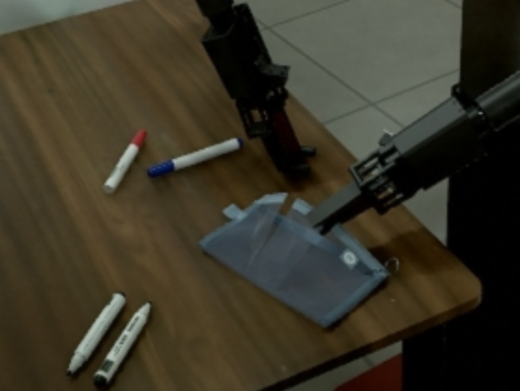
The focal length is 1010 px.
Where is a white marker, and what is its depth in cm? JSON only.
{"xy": [143, 313], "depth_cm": 121.0}
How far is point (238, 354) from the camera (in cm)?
116.5
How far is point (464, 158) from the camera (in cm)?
125.6
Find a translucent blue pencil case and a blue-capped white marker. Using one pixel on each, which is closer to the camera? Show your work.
Translucent blue pencil case: at (292, 253), depth ~ 126.0 cm
Blue-capped white marker: at (219, 148), depth ~ 149.2 cm
Comparison: 126.0 < 149.2
Closer to the camera: translucent blue pencil case
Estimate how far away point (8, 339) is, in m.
1.206
